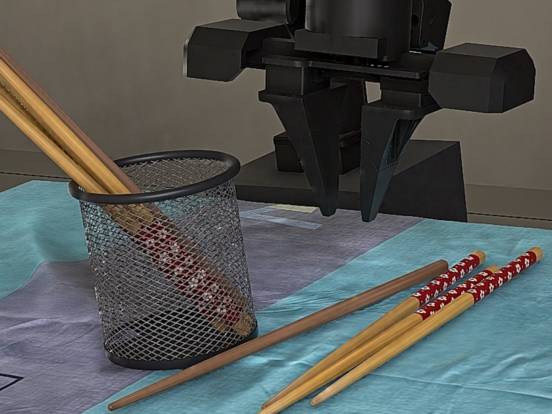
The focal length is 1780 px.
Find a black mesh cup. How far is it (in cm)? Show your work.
Location: (189, 343)
Edges: (91, 269), (245, 251)
Span in the image = sqrt((245 - 91)**2 + (269 - 251)**2) = 155 px
Physical span ~ 8.2 cm
Distance from the camera = focal length * physical span / span in the image = 1780 * 8.2 / 155 = 94.2 cm
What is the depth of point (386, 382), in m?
0.887
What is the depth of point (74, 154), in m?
0.937
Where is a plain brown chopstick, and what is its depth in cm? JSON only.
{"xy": [172, 380], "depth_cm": 90.9}
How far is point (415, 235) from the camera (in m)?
1.126
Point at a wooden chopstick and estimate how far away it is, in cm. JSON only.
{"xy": [56, 127], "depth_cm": 92.2}
